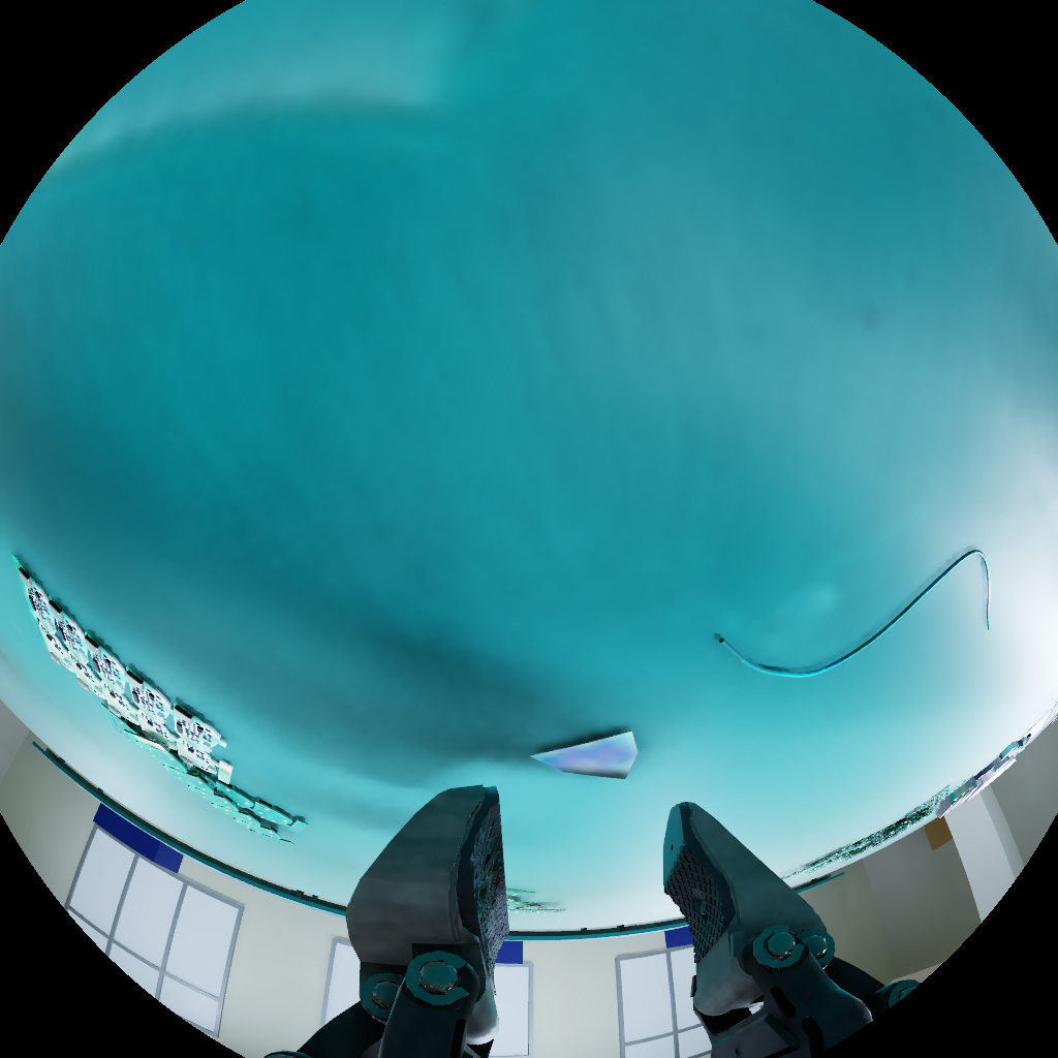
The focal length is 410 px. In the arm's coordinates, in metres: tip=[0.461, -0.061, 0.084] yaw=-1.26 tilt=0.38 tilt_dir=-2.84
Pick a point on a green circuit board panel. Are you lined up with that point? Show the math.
Green circuit board panel: at (200, 789)
Going straight down, the gripper lands at: (579, 770)
Offset right in the image ≈ -0.179 m
Offset up in the image ≈ -0.075 m
Image right, in the arm's axes = (cos(yaw), sin(yaw)) = (cos(-1.26), sin(-1.26)) = (0.306, -0.952)
Image up, in the arm's axes = (-sin(yaw), cos(yaw)) = (0.952, 0.306)
Move = offset right * image right + offset up * image up = -0.179 * (0.306, -0.952) + (-0.075) * (0.952, 0.306) = (-0.126, 0.147) m
Target = tip + move = (0.461, -0.061) + (-0.126, 0.147) = (0.335, 0.086) m
Length of the move = sqrt((-0.126)^2 + 0.147^2) = 0.194 m
Lined up (within 0.02 m)? 0.194 >= 0.02, so no
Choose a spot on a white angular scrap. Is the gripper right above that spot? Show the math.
White angular scrap: at (617, 752)
Going straight down, the gripper lands at: (579, 770)
Offset right in the image ≈ 0.007 m
Offset up in the image ≈ 0.013 m
Image right, in the arm's axes = (cos(yaw), sin(yaw)) = (cos(-1.26), sin(-1.26)) = (0.306, -0.952)
Image up, in the arm's axes = (-sin(yaw), cos(yaw)) = (0.952, 0.306)
Move = offset right * image right + offset up * image up = 0.007 * (0.306, -0.952) + 0.013 * (0.952, 0.306) = (0.015, -0.003) m
Target = tip + move = (0.461, -0.061) + (0.015, -0.003) = (0.476, -0.064) m
Length of the move = sqrt(0.015^2 + (-0.003)^2) = 0.015 m
Lined up (within 0.02 m)? 0.015 < 0.02, so yes
